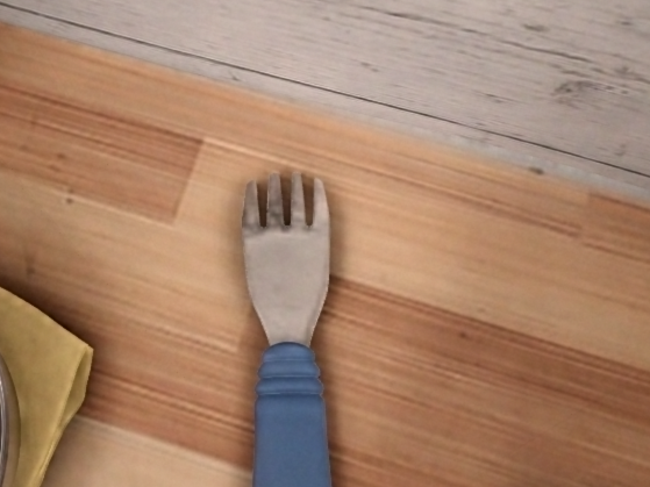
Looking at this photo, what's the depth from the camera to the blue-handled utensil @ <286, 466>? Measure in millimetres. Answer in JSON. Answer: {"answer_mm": 221}
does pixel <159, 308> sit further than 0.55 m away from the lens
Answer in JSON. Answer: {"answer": false}
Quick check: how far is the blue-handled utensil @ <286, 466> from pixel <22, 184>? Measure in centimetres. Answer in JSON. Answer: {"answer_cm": 11.8}
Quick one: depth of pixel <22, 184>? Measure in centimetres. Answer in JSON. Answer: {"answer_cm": 24.8}
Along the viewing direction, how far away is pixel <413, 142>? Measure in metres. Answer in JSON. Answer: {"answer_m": 0.255}
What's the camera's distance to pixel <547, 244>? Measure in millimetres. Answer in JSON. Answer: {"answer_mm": 248}
